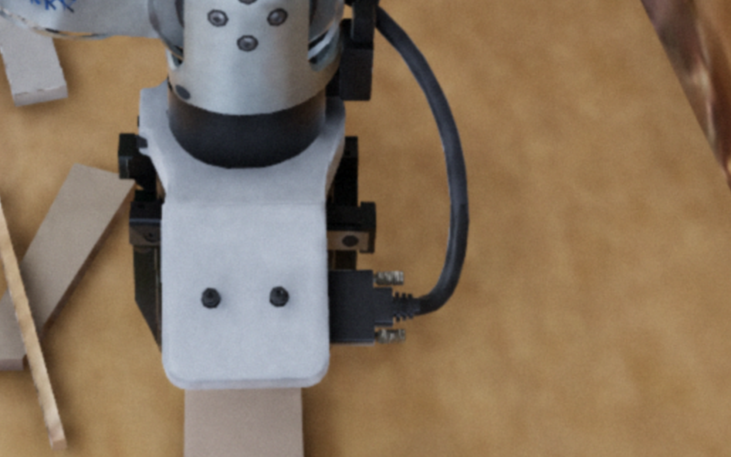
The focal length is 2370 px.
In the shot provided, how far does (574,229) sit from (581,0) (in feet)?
0.355

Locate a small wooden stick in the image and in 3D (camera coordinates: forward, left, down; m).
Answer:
(24,307), at (0.832, 0.119, 0.028)

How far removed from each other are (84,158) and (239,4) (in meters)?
0.228

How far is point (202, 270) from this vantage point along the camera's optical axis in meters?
0.701

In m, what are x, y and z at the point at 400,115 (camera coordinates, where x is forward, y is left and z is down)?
(0.904, -0.014, -0.043)

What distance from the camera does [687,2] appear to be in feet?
2.923

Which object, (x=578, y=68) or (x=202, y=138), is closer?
(x=202, y=138)

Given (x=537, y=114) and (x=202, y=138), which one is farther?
(x=537, y=114)

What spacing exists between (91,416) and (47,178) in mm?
102

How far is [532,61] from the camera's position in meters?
0.921

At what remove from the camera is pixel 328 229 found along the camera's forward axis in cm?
75.0

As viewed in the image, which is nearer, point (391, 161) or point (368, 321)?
point (368, 321)

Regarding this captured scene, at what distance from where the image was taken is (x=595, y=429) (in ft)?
2.739

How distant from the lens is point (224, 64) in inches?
27.05

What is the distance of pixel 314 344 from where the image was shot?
27.43 inches

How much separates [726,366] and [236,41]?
26.0 centimetres

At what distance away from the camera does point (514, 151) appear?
898 mm

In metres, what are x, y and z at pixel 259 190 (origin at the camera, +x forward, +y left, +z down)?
(0.714, 0.032, -0.011)
